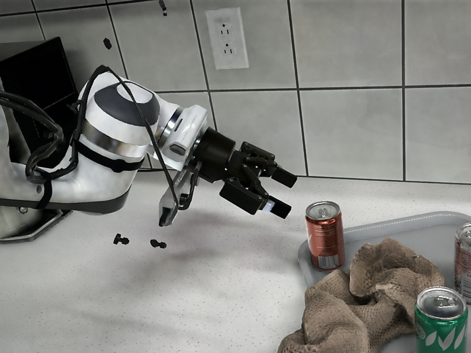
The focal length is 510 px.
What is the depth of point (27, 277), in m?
0.957
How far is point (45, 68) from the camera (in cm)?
105.3
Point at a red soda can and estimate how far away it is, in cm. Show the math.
Pixel: (317, 213)
Opposite edges: (321, 200), (329, 271)
Size in the image = √((329 - 321)² + (271 - 200)²) = 71 px
Actual size ≈ 11.3 cm
Depth = focal length × actual size / size in the image = 510 × 11.3 / 71 = 81.2 cm
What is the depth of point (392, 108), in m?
0.970
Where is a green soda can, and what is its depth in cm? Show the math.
Pixel: (449, 331)
Opposite edges: (414, 319), (467, 319)
Size in the image = 467 - 414 = 53 px
Actual size ≈ 5.7 cm
Depth = focal length × actual size / size in the image = 510 × 5.7 / 53 = 54.8 cm
